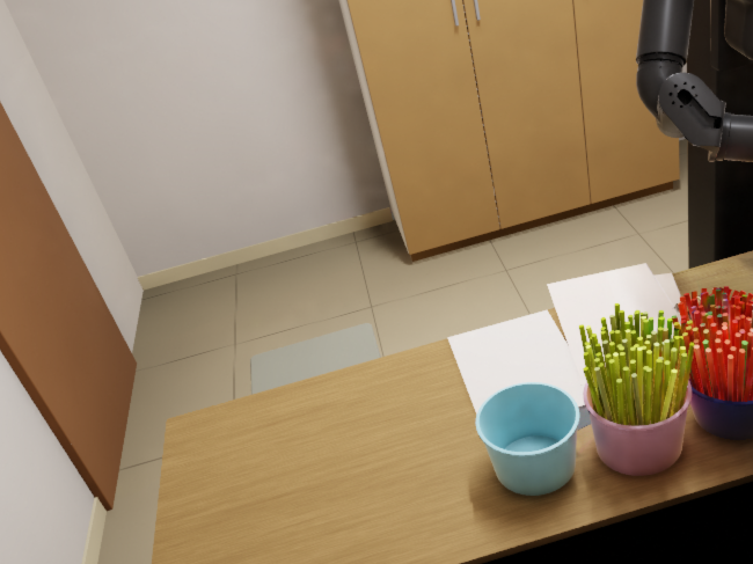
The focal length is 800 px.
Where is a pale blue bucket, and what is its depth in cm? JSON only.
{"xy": [526, 419], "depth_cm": 132.1}
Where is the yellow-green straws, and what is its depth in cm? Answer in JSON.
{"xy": [640, 395], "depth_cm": 118.2}
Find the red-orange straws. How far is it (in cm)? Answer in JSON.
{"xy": [730, 393], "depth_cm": 117.4}
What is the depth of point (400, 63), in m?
2.893
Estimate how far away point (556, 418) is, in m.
1.296
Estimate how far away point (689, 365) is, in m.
1.169
